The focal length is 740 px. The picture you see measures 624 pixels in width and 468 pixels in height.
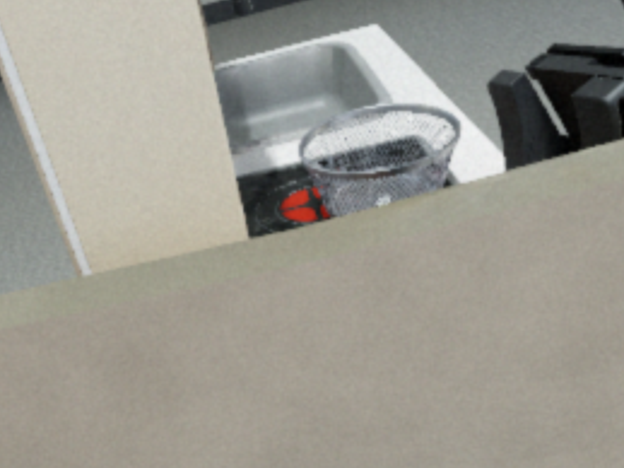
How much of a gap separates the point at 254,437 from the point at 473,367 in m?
0.097

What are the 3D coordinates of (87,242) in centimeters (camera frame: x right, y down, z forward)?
(-10.3, 0.4, 32.8)

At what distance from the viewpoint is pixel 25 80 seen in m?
0.288

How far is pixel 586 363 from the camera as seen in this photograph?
0.330 m

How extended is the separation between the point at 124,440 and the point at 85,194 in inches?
4.35

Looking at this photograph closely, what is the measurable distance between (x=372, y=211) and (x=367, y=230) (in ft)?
0.045

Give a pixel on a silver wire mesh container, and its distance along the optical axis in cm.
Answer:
(338,119), 58.2 cm

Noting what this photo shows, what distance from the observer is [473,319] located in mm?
308

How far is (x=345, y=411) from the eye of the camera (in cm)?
32.2

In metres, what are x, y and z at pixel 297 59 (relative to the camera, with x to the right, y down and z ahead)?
(-0.023, -0.202, 0.901)

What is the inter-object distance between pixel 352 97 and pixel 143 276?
590mm

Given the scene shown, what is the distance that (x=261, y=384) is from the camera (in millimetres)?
307

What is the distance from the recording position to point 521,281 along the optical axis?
0.303m

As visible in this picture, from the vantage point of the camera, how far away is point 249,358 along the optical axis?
299 mm

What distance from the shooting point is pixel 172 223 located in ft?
1.095
